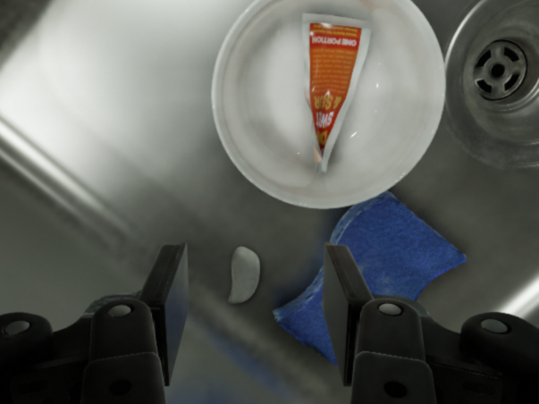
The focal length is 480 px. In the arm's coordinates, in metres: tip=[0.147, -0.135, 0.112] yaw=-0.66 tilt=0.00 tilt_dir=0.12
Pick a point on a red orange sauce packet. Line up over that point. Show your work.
Red orange sauce packet: pixel (342, 60)
Where the gripper would land: (254, 183)
Gap right in the picture ≈ 0.051 m
Gap up in the picture ≈ 0.062 m
Picture right, in the arm's axes = (cos(yaw), sin(yaw)) = (cos(-0.66), sin(-0.66)) = (0.790, -0.613)
Picture up, in the arm's axes = (-sin(yaw), cos(yaw)) = (0.613, 0.790)
Move = gap right × picture right + gap up × picture up = 0.051 × (0.790, -0.613) + 0.062 × (0.613, 0.790) = (0.078, 0.018) m
Goal = tip + move = (0.147, -0.135) + (0.078, 0.018) = (0.225, -0.117) m
Length of the move = √(0.078² + 0.018²) = 0.080 m
Lined up before the move (within 0.02 m)? 0.080 ≥ 0.02, so no
